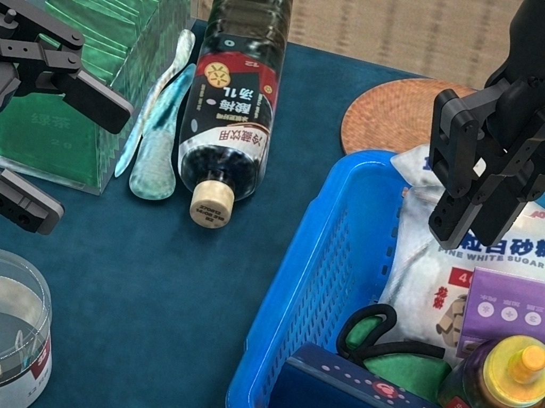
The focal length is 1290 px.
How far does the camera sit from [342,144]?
1059 mm

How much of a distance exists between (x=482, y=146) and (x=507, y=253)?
202 mm

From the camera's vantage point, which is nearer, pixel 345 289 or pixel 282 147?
pixel 345 289

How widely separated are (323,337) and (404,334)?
55 mm

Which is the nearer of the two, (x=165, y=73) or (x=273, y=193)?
(x=273, y=193)

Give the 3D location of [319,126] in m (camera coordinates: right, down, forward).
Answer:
(0.039, -0.065, 1.078)

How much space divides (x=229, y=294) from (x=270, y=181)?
12.4cm

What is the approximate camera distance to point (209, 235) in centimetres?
98.0

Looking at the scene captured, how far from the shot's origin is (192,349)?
35.50 inches

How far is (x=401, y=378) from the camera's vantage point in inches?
32.90

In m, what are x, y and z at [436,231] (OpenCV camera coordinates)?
(0.091, 0.015, 0.717)

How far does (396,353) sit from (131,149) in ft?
0.94

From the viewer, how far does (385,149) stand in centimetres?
105.7

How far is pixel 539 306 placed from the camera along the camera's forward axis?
78.7cm

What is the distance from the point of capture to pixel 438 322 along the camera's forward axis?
87.1cm

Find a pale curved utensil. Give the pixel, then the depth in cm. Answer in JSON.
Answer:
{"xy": [187, 35], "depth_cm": 112.2}

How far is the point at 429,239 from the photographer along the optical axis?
0.88m

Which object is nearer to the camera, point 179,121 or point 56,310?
point 56,310

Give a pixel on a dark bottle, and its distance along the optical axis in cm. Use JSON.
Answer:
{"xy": [244, 74], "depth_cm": 101.1}
